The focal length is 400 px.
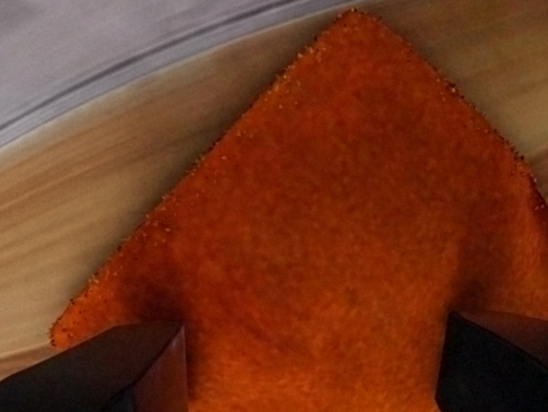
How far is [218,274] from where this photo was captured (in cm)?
7.1

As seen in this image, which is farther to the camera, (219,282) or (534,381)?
(219,282)

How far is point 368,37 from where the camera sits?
2.70 inches

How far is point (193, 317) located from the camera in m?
0.072

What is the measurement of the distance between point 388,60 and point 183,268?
5.4cm

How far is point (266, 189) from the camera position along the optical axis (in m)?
0.071

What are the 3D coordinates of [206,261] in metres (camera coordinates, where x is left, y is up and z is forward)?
(0.012, -0.010, 0.071)

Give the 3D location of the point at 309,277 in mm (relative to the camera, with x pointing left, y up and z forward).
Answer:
(-6, -13, 71)

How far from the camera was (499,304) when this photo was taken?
7.3 cm

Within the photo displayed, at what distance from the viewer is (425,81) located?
0.068m

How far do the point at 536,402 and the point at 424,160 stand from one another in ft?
0.148

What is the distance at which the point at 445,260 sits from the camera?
7.1cm

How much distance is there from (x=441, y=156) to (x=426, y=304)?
0.029m

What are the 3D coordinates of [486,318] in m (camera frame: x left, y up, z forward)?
(-0.039, -0.021, 0.064)

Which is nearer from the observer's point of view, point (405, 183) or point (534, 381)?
point (534, 381)

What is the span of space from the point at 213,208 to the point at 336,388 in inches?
1.69

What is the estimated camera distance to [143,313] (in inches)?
2.84

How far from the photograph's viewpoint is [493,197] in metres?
0.067

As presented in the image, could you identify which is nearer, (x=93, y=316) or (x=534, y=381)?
(x=534, y=381)

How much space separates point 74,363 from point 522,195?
0.082 metres
